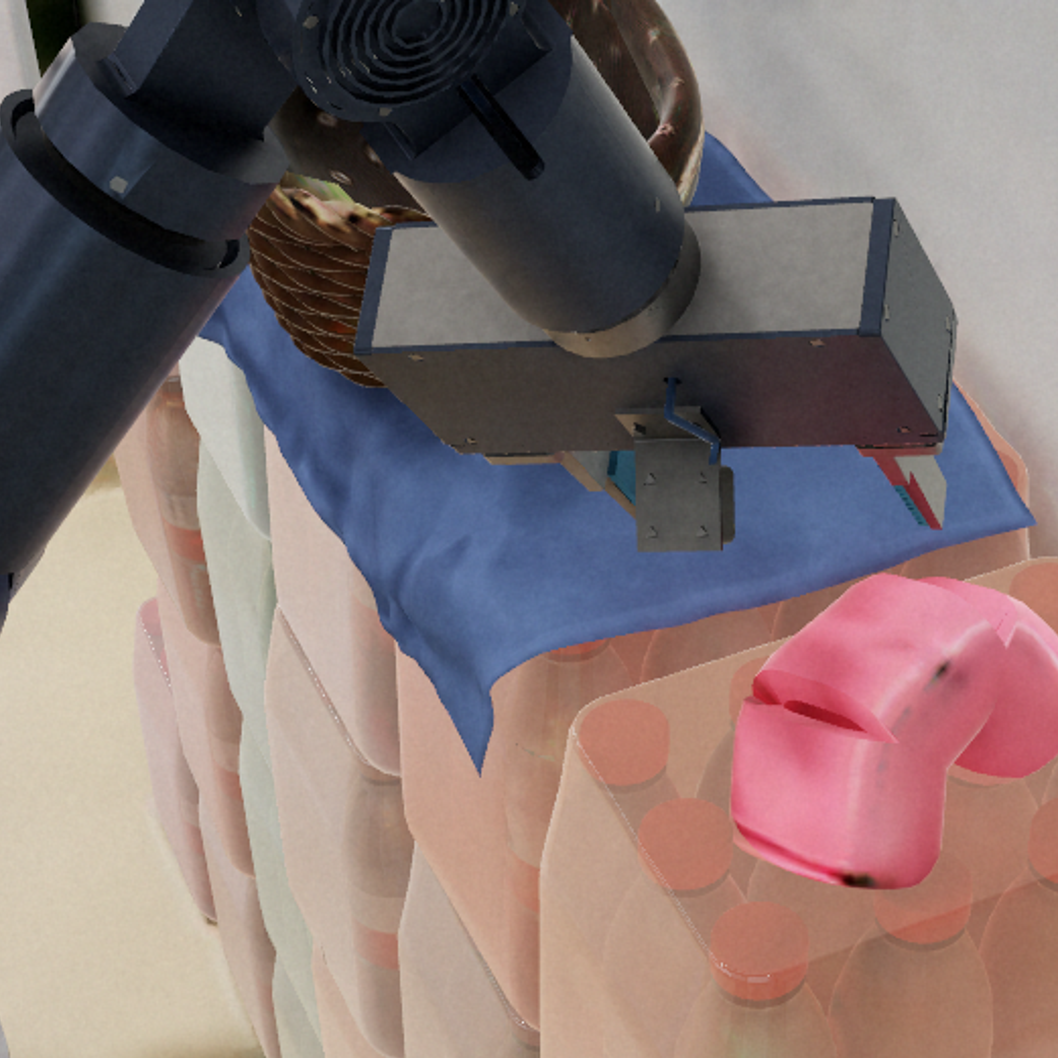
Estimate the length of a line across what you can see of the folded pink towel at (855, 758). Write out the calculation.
Actual size: about 12.9 cm
Edge pixels: (756, 850), (1024, 603)
Size in the image = sqrt((1024 - 756)^2 + (850 - 603)^2) = 364 px
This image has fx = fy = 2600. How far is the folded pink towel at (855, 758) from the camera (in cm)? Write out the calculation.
Depth = focal length * actual size / size in the image = 2600 * 12.9 / 364 = 92.1 cm
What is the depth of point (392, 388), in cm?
77.7
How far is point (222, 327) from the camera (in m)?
1.275
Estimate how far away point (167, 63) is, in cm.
62.8
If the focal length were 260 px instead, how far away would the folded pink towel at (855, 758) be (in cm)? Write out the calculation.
Depth = focal length * actual size / size in the image = 260 * 12.9 / 364 = 9.2 cm
